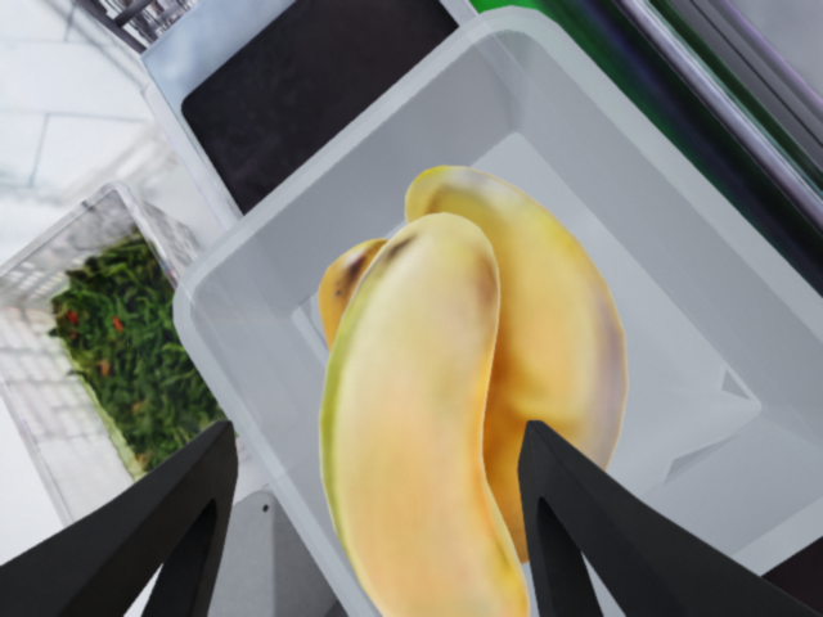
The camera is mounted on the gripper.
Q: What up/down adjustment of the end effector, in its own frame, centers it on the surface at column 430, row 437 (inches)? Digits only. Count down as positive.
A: 0.8
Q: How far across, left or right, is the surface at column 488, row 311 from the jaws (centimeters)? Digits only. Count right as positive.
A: 2.9
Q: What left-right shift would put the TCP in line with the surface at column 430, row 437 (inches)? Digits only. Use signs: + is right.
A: 0.5
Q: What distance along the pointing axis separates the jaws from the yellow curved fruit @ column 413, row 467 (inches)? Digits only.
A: 0.7
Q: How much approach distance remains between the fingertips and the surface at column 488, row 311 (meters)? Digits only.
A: 0.044
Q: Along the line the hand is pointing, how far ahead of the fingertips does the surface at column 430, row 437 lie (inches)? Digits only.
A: 0.8
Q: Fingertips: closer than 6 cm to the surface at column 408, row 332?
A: Yes.
